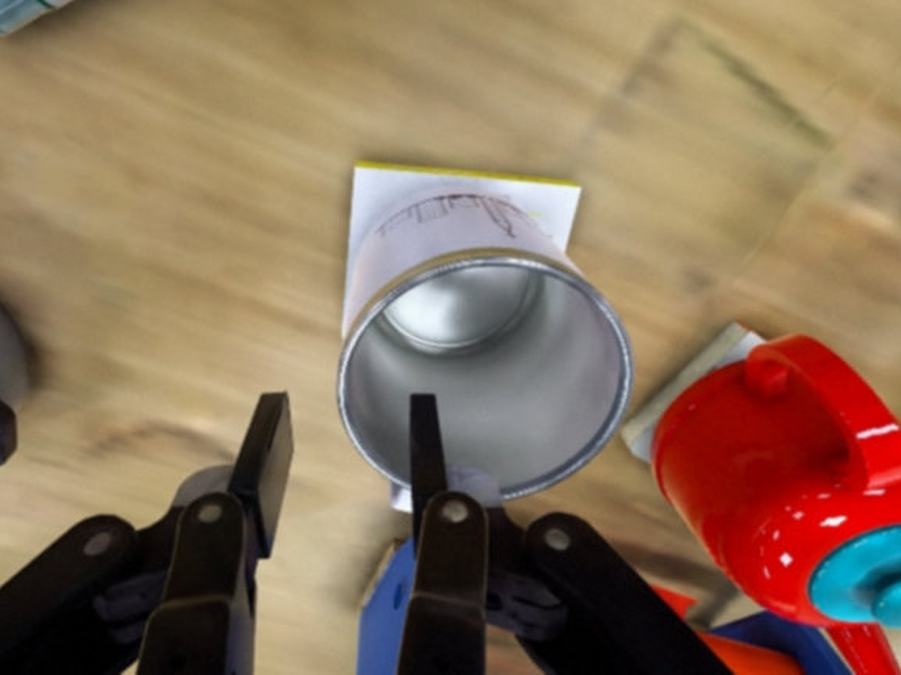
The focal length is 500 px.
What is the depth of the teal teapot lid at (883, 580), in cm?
19.7
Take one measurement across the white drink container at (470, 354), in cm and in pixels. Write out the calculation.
Physical size: about 11.3 cm
Endpoints: (382, 216), (552, 484)
Apparent size = sqrt((552 - 382)^2 + (484 - 216)^2) = 317 px
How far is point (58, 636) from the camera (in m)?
0.089
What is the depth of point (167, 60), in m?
0.211
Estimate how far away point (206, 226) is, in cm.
24.2
